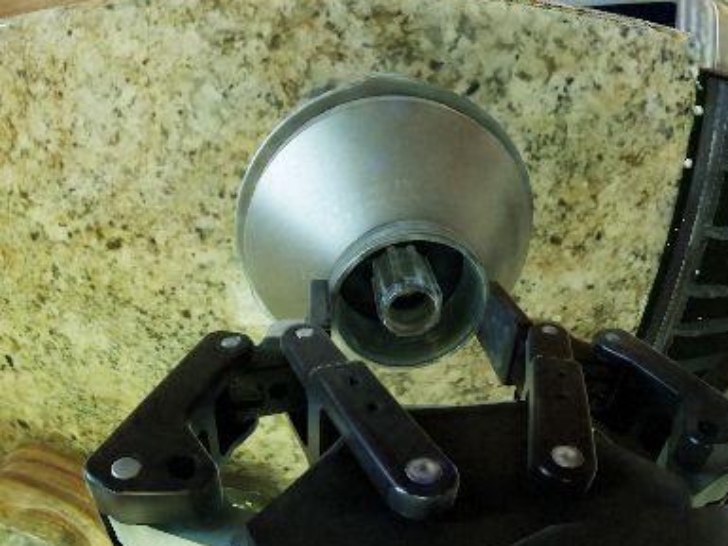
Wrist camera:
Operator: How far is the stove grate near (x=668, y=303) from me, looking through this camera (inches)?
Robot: Approximately 14.0 inches.
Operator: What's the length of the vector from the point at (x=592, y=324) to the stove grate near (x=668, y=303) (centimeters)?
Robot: Approximately 7.5 centimeters.
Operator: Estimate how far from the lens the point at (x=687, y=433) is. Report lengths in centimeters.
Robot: Approximately 7.7 centimeters.
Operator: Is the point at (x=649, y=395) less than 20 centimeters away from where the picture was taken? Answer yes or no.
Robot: Yes.
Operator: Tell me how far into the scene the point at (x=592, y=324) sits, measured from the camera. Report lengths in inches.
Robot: Approximately 15.1 inches.
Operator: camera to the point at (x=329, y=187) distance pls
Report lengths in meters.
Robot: Approximately 0.158 meters.
